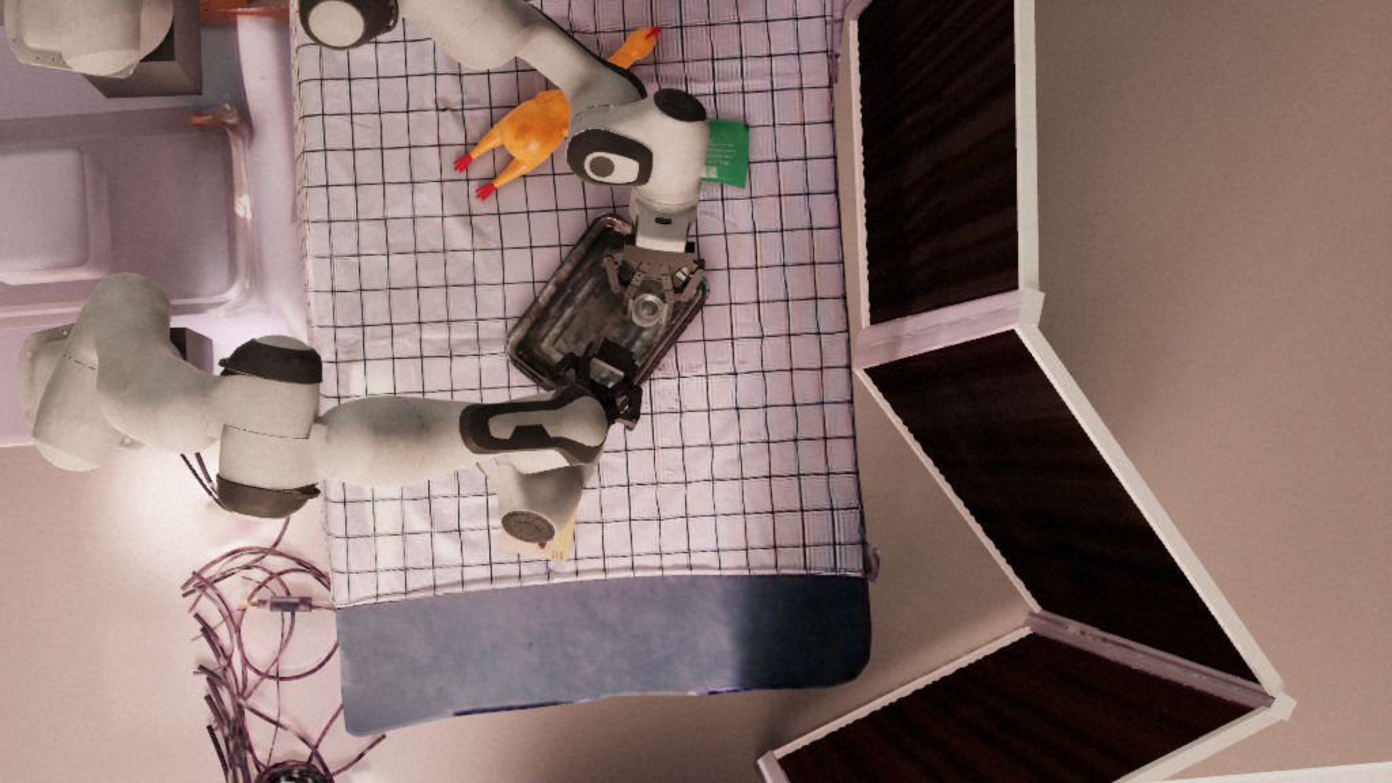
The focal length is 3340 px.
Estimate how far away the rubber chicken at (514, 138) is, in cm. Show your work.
Actual span ≈ 7.9 cm
Edge pixels: (500, 120), (536, 166)
Apparent span = √((536 - 500)² + (166 - 120)²) = 58 px
Distance from the camera = focal length × actual span / apparent span = 3340 × 7.9 / 58 = 454.9 cm
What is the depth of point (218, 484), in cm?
391.1
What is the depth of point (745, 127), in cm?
453.6
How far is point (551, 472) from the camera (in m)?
4.21
